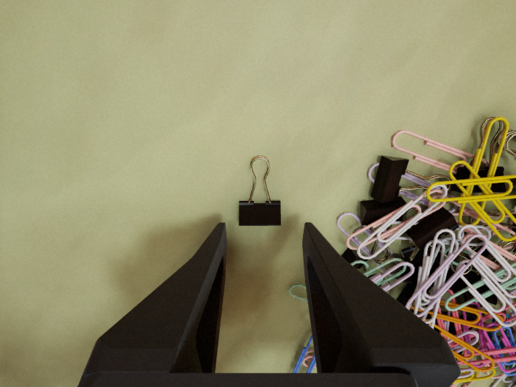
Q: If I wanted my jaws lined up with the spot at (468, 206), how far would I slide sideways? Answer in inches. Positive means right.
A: +4
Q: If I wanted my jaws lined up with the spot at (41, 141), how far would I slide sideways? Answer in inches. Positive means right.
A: -4
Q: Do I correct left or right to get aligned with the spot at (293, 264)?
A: right
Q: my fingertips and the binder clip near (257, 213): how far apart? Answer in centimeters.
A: 1
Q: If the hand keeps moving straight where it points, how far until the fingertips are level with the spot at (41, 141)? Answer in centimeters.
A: 2
